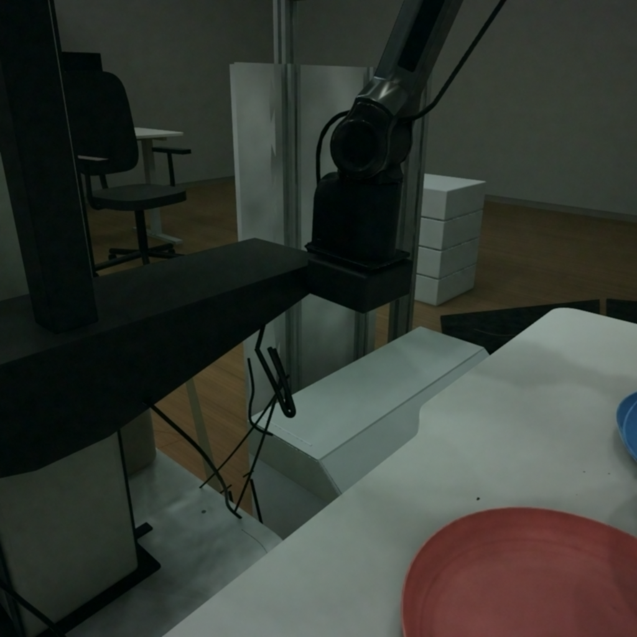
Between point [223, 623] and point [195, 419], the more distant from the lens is point [195, 419].
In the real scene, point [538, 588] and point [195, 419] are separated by 64.7 inches, point to point.
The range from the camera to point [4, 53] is 15.1 inches.
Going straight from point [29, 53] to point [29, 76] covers 0.6 inches.
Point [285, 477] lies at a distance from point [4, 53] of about 38.4 inches.
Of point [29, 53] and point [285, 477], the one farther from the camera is point [285, 477].
